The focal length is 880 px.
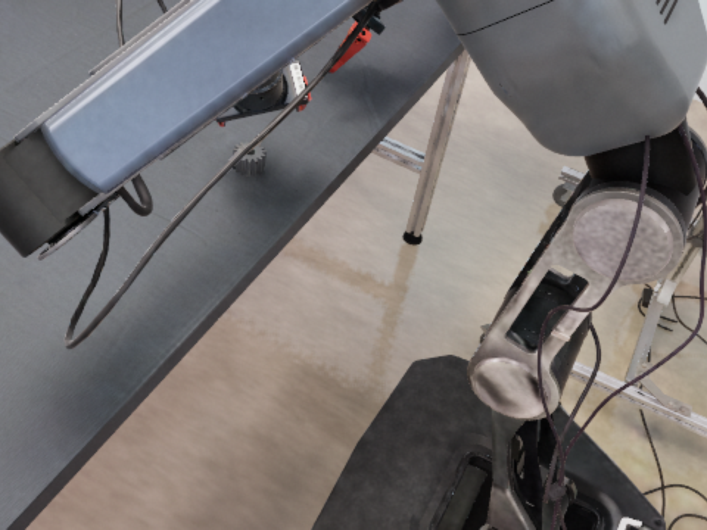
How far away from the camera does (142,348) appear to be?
36.12 inches

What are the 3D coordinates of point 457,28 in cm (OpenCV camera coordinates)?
(9.7, -22.1, 82.3)

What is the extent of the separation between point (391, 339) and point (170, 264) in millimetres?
1205

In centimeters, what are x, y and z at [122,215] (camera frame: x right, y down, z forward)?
(-27.3, -5.8, 104.9)

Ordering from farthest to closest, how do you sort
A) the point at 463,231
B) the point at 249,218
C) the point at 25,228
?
the point at 463,231
the point at 249,218
the point at 25,228

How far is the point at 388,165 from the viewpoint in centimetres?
263.1

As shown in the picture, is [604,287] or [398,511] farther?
[398,511]

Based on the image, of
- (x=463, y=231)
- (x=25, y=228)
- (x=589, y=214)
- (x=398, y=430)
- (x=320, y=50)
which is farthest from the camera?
(x=463, y=231)

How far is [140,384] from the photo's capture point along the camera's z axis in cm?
88.6

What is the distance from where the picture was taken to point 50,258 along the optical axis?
3.233 feet

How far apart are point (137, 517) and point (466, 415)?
67.8 centimetres

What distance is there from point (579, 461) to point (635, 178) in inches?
31.95

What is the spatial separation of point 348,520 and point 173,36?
3.319 ft

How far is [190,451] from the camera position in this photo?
1.86 metres

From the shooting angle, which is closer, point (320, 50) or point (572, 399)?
point (320, 50)

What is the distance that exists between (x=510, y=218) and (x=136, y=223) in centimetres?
166.1

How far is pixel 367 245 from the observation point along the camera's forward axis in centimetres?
237.8

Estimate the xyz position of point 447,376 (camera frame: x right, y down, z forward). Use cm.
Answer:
(18.0, 21.4, 169.7)

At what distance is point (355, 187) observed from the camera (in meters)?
2.54

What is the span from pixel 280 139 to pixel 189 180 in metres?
0.15

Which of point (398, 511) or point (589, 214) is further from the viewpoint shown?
point (398, 511)

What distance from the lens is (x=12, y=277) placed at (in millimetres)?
958

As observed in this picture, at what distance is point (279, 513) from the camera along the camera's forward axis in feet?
5.88
